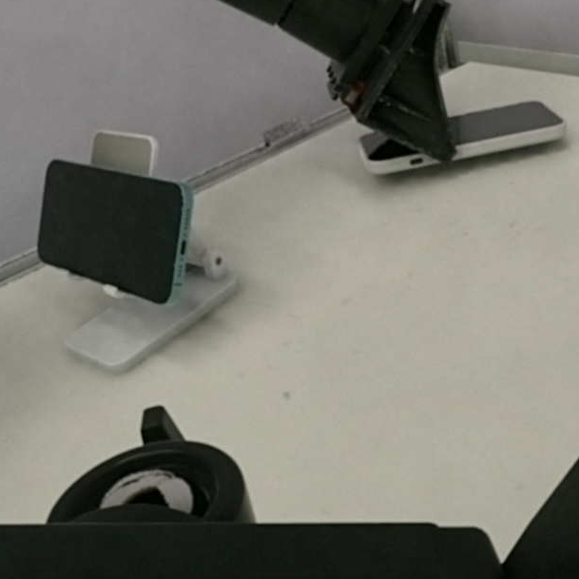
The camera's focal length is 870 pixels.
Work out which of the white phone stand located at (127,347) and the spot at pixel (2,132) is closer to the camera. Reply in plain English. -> It's the white phone stand located at (127,347).
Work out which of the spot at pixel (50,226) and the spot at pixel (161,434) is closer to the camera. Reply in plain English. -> It's the spot at pixel (161,434).
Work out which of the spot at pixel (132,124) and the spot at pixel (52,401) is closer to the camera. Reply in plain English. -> It's the spot at pixel (52,401).
